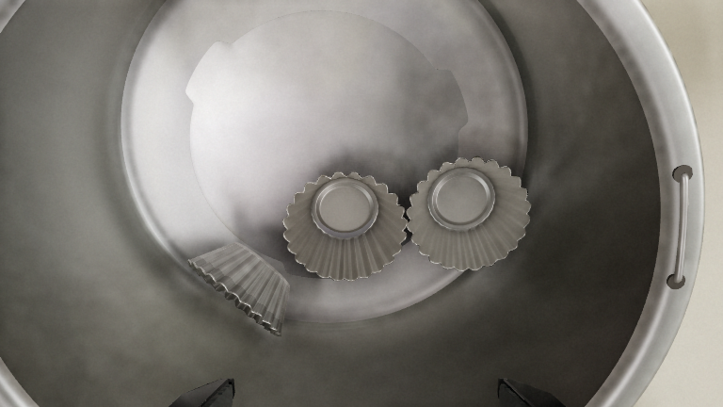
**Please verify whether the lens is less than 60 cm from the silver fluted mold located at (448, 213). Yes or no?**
yes

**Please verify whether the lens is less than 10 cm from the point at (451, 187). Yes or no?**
no

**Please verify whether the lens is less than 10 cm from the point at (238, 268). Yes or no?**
no

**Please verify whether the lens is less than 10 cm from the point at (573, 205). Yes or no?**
no

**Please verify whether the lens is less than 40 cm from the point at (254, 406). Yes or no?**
yes

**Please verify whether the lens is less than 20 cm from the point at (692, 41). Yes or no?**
no

